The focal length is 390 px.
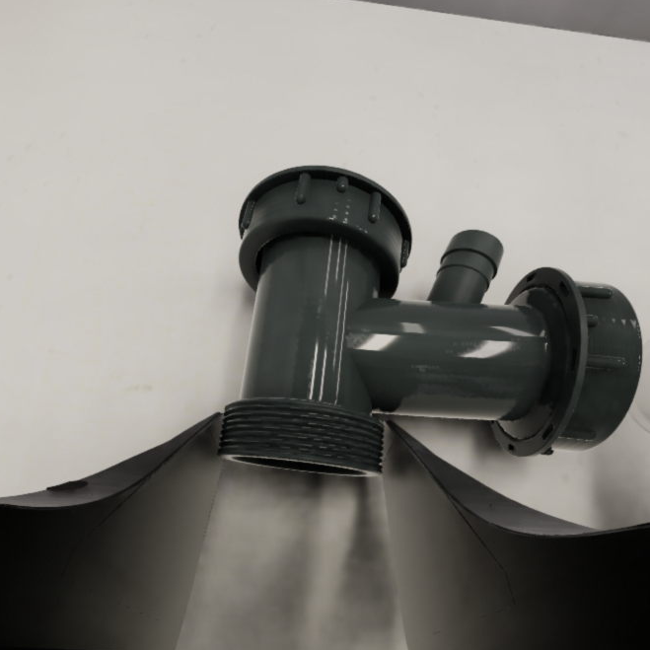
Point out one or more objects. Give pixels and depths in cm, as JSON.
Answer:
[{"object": "union nut", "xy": [592, 415], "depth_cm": 12.0}]

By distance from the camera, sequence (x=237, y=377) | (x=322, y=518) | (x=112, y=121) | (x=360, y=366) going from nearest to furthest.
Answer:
(x=360, y=366) < (x=322, y=518) < (x=237, y=377) < (x=112, y=121)

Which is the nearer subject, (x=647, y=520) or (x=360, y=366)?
(x=360, y=366)

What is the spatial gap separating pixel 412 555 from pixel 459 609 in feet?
0.09

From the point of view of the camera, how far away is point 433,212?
0.741 ft

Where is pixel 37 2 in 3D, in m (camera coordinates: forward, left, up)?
(0.291, 0.195, 0.211)

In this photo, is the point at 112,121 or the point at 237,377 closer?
the point at 237,377

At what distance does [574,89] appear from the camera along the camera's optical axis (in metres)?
0.28

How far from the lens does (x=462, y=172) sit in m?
0.24

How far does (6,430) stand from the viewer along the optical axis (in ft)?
0.51

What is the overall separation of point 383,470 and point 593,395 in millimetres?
69

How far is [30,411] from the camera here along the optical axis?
0.16m

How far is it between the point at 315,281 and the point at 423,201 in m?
0.12

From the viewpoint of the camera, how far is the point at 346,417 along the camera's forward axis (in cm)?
11.3

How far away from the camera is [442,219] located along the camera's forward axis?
22.4 cm

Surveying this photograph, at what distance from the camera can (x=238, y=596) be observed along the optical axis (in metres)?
0.13

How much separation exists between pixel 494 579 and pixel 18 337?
0.689ft

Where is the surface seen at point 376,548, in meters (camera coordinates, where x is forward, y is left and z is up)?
(0.143, -0.020, -0.090)
